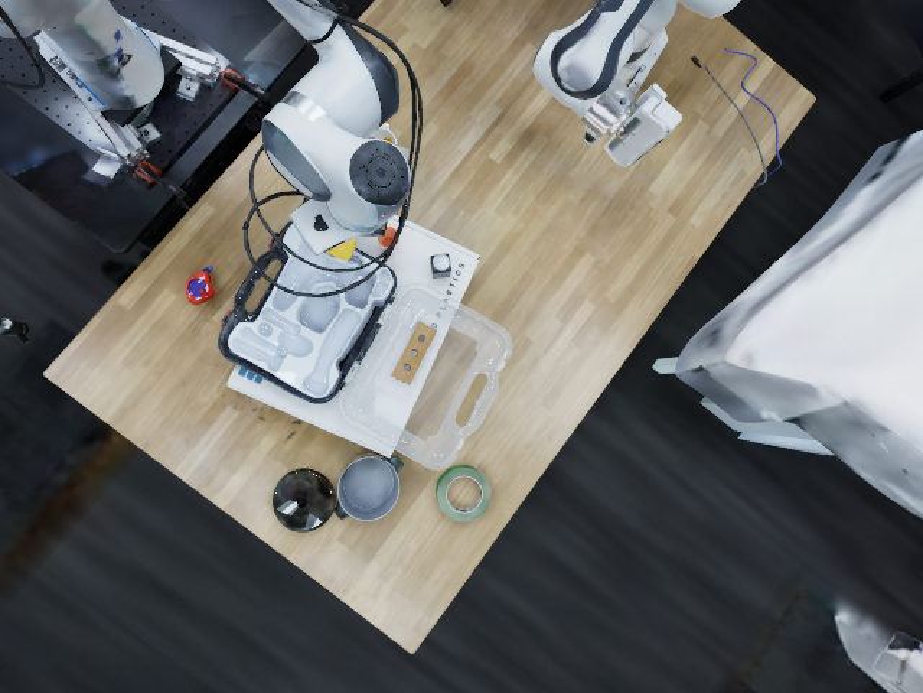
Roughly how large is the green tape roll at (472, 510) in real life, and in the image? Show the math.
Actual span ≈ 11.3 cm
Edge pixels: (462, 464), (462, 521)
Span in the image = 521 − 464 = 57 px
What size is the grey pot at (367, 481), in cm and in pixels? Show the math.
Actual span ≈ 13.3 cm
Edge pixels: (363, 521), (373, 453)
Span in the image = √((373 − 363)² + (521 − 453)²) = 69 px
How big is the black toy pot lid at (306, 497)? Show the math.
Actual span ≈ 12.1 cm
Edge pixels: (281, 523), (326, 478)
Span in the image = √((326 − 281)² + (523 − 478)²) = 64 px
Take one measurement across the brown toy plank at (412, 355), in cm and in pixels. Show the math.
Actual span ≈ 11.5 cm
Edge pixels: (400, 380), (428, 326)
Span in the image = √((428 − 400)² + (380 − 326)²) = 61 px
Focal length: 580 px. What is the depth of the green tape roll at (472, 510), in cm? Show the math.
Distance = focal length × actual span / span in the image = 580 × 11.3 / 57 = 115.0 cm
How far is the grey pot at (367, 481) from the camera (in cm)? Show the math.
Distance = focal length × actual span / span in the image = 580 × 13.3 / 69 = 111.8 cm
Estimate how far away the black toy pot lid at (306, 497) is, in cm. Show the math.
Distance = focal length × actual span / span in the image = 580 × 12.1 / 64 = 109.7 cm
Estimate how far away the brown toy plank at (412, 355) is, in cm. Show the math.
Distance = focal length × actual span / span in the image = 580 × 11.5 / 61 = 109.3 cm
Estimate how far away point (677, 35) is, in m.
1.328
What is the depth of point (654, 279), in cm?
128.0
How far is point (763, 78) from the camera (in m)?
1.348
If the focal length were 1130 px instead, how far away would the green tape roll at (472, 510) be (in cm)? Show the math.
Distance = focal length × actual span / span in the image = 1130 × 11.3 / 57 = 224.0 cm
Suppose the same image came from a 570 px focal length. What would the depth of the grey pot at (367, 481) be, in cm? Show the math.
Distance = focal length × actual span / span in the image = 570 × 13.3 / 69 = 109.9 cm
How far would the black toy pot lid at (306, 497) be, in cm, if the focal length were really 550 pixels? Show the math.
Distance = focal length × actual span / span in the image = 550 × 12.1 / 64 = 104.0 cm
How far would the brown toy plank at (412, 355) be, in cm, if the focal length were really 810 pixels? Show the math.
Distance = focal length × actual span / span in the image = 810 × 11.5 / 61 = 152.7 cm
